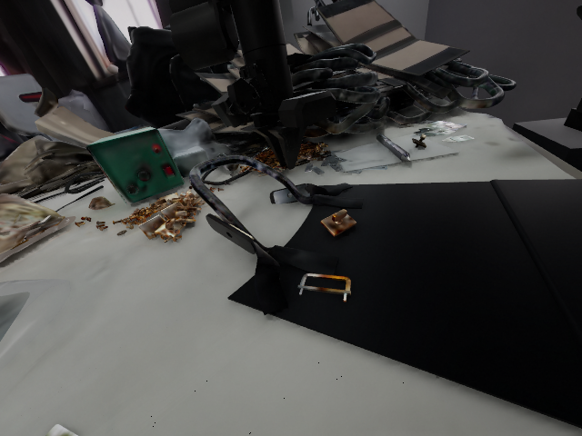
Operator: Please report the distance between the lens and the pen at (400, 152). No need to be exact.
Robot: 28cm
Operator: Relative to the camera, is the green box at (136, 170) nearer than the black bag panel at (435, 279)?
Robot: no
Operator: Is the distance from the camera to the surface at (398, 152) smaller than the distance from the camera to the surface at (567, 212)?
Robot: no
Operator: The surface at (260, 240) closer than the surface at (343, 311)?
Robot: no
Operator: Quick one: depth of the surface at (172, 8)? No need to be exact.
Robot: 24cm
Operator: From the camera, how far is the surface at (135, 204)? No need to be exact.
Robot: 34cm
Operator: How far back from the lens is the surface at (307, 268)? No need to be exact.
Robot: 15cm
